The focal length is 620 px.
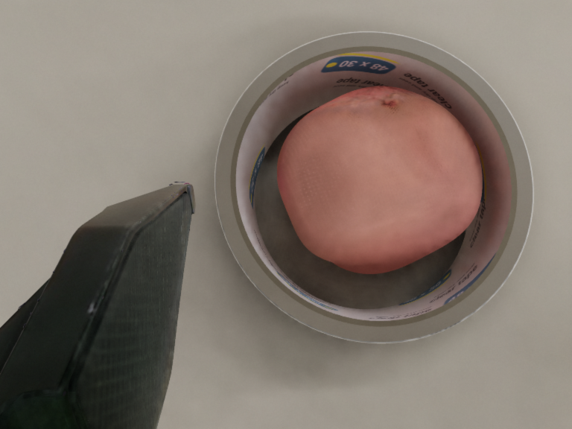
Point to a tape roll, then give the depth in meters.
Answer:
(436, 308), 0.164 meters

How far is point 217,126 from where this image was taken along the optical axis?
221mm

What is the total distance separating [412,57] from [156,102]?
0.097 m

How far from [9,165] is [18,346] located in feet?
0.598

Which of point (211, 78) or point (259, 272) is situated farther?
point (211, 78)

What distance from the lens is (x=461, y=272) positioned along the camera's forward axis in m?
0.189

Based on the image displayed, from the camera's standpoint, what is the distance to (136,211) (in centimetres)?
8.4

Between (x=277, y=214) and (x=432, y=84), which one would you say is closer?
(x=432, y=84)

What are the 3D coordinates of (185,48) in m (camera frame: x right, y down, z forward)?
(-0.036, -0.060, 0.224)

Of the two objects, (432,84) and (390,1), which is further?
(390,1)

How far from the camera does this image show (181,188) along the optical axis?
0.326 ft

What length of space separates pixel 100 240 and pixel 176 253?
2.1 centimetres

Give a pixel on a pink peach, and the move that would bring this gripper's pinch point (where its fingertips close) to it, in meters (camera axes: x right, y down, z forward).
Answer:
(389, 212), offset (0.010, 0.005, 0.054)

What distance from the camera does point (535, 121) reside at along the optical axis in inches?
8.44

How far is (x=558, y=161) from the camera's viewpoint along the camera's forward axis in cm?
21.3

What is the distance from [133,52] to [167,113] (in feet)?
0.086

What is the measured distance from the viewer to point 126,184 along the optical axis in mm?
221

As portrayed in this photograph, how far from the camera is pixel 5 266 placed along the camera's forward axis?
0.221 meters

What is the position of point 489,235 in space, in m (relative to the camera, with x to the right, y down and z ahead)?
(0.059, 0.006, 0.179)
